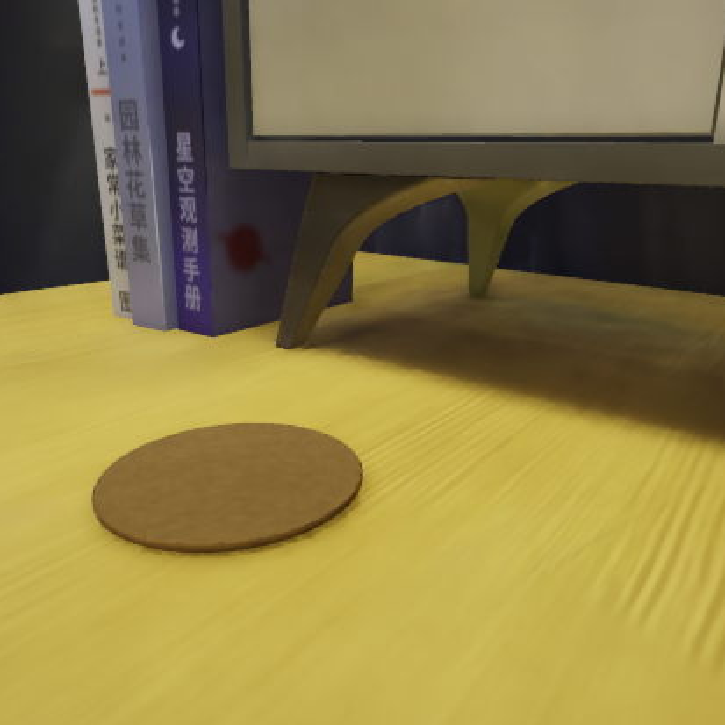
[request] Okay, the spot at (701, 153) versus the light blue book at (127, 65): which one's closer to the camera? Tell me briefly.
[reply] The spot at (701, 153), I think.
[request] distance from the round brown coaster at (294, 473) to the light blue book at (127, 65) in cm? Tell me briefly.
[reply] Estimated: 32.2 cm.
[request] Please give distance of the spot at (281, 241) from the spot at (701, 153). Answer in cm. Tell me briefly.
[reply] roughly 32.1 cm
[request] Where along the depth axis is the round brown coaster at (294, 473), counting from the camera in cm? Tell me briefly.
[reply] Maybe 24.7 cm.
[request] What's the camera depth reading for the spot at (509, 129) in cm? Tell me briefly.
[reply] Roughly 28.0 cm.
